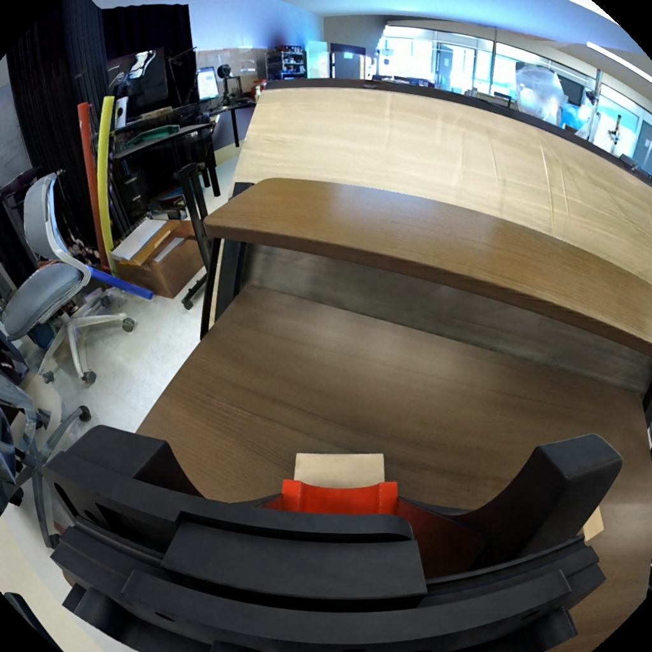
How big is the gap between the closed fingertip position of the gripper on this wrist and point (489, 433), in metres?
0.195

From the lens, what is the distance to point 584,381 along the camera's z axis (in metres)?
0.272

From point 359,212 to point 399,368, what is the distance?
169 mm

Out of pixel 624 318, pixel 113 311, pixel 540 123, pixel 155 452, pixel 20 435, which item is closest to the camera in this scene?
pixel 155 452

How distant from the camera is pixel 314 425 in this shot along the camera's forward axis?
0.263 m

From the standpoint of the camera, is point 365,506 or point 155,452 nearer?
point 155,452

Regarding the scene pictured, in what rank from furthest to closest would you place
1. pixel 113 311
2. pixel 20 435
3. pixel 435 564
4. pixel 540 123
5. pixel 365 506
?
1. pixel 113 311
2. pixel 20 435
3. pixel 540 123
4. pixel 365 506
5. pixel 435 564

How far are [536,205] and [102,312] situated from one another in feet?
6.414

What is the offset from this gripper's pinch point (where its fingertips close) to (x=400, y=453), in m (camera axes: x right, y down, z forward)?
(0.062, 0.024, 0.109)

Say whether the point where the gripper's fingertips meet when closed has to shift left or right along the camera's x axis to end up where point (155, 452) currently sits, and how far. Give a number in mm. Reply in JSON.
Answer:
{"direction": "left", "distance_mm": 34}

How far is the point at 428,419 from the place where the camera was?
0.262 m

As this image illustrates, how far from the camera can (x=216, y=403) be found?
27.8 centimetres

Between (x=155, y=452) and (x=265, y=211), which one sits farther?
(x=265, y=211)

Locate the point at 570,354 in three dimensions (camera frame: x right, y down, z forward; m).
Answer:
(0.315, 0.037, 0.280)

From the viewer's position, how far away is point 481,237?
0.247 m

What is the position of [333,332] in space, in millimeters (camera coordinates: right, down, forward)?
(9, 8, 340)

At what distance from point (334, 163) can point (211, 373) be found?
0.303 meters

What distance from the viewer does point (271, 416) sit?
0.886 feet

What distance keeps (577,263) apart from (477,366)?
0.168m

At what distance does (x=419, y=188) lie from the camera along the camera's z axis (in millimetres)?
314

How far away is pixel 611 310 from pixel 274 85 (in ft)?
1.770

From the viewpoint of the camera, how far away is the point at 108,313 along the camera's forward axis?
4.514 feet

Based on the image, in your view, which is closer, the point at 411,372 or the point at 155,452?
the point at 155,452

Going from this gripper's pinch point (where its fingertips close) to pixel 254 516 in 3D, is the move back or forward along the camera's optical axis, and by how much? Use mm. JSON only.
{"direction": "back", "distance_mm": 103}

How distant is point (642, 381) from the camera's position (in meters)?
0.238

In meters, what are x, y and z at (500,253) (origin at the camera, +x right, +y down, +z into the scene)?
(0.161, -0.067, 0.228)

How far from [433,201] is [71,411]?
156.9 cm
